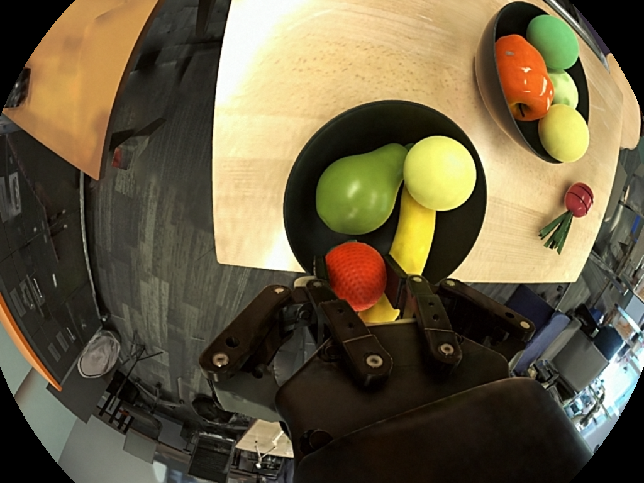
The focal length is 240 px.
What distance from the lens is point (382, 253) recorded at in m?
0.246

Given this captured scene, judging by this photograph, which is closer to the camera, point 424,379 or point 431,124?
point 424,379

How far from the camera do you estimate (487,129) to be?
0.197m

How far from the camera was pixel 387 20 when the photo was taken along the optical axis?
150mm

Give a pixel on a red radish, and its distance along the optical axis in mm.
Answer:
[581, 195], 188 mm

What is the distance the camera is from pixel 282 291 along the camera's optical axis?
0.348 feet

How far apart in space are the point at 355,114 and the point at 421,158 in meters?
0.056

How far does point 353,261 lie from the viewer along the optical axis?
0.137 m

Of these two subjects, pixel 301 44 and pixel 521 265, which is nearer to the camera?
pixel 301 44

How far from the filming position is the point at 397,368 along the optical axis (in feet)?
0.220

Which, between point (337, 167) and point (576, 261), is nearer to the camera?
point (337, 167)

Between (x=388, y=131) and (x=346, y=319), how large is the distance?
0.172 m

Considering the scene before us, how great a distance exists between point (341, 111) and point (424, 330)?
192mm

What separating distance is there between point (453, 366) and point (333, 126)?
6.23 inches

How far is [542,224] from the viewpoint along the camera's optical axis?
0.818 feet

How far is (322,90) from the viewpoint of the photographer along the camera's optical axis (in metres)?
0.185

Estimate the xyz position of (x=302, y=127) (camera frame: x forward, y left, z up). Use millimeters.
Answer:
(200, 18, 104)

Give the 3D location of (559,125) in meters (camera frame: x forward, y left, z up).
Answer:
(0.118, -0.213, 0.104)

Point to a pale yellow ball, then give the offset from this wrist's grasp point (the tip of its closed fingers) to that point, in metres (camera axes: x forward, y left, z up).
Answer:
(429, 180), offset (-0.016, -0.053, 0.061)
